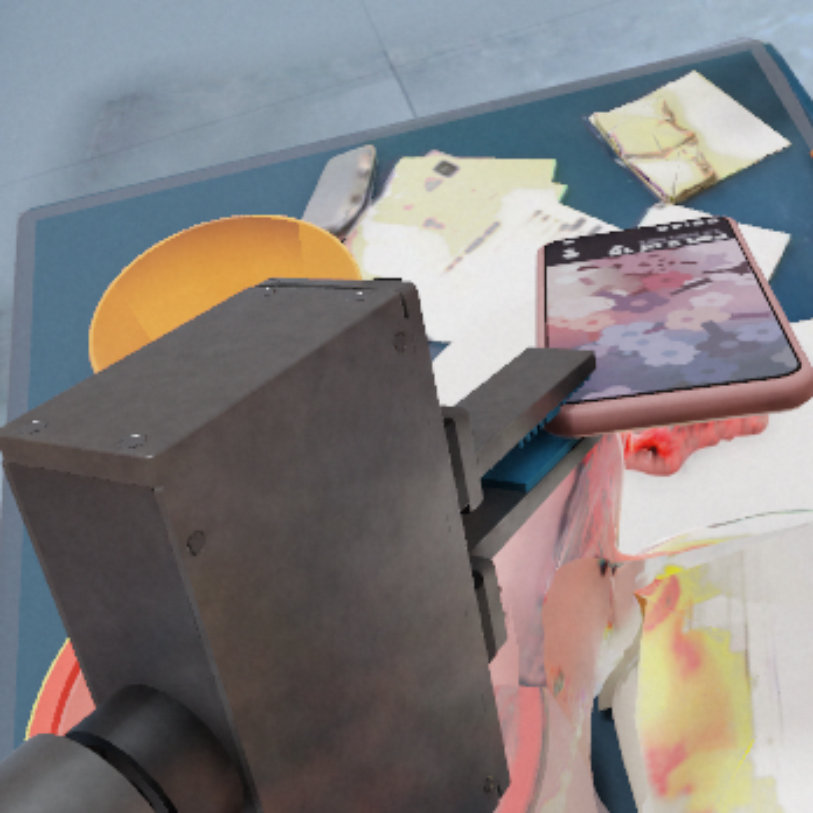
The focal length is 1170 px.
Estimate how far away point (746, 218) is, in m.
0.773
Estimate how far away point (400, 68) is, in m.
2.163
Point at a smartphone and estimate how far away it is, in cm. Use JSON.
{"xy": [643, 316], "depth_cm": 38.6}
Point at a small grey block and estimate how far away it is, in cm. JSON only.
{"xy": [332, 209], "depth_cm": 82.0}
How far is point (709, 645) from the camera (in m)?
0.459
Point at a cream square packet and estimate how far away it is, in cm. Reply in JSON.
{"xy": [676, 143], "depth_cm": 81.3}
